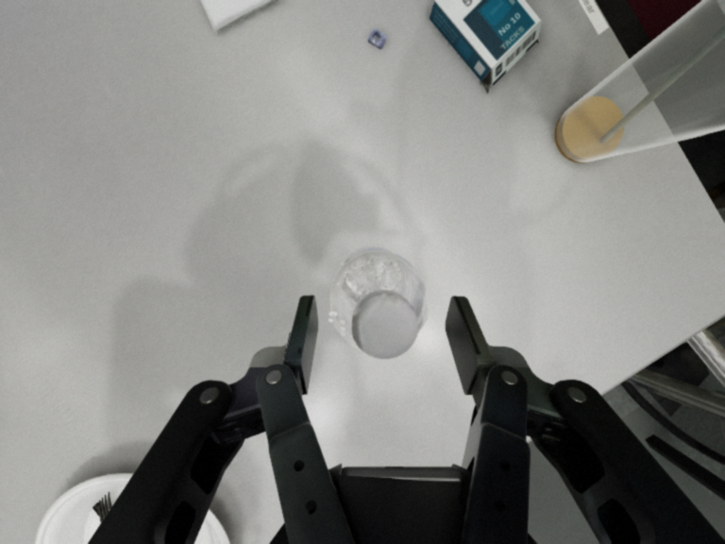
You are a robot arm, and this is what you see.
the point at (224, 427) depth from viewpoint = 0.091 m
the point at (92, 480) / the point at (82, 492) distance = 0.023 m
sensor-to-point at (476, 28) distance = 0.277 m
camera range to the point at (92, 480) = 0.318 m
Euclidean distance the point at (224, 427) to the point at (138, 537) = 0.030 m
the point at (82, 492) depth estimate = 0.322 m
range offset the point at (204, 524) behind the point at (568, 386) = 0.261 m
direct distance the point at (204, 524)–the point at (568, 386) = 0.454 m
